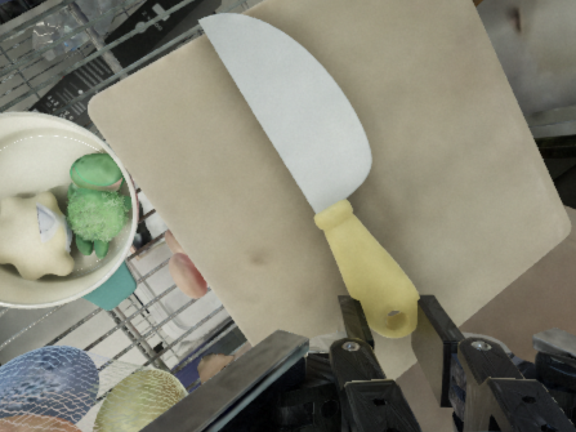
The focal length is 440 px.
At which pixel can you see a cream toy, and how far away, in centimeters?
(34, 250), 31.2 centimeters

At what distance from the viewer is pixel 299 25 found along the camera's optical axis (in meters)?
0.159

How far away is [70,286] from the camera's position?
0.323 meters

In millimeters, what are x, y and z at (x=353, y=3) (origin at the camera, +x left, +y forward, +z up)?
(-24, 164, 78)

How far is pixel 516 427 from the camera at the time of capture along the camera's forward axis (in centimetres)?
8.0

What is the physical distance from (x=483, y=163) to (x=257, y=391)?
139 millimetres

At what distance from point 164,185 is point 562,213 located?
0.173 m

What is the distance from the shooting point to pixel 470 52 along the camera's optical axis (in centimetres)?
17.9

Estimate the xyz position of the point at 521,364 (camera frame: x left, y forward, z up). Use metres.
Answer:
(-0.063, 0.119, -0.040)

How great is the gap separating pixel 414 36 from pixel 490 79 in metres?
0.039

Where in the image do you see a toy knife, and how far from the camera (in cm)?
[258,68], 14.5 cm

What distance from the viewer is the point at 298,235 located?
16.4 centimetres

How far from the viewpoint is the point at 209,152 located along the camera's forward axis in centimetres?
15.3

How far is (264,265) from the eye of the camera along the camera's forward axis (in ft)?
0.530

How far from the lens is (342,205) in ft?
0.485

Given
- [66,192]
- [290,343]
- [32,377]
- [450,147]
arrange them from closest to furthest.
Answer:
1. [290,343]
2. [450,147]
3. [32,377]
4. [66,192]

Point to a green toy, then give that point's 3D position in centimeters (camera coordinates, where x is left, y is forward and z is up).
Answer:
(110, 210), at (12.9, 32.6, 0.4)

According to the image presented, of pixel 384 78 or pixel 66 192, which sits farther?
pixel 66 192

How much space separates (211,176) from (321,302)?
0.063m

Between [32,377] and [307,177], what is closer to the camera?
[307,177]
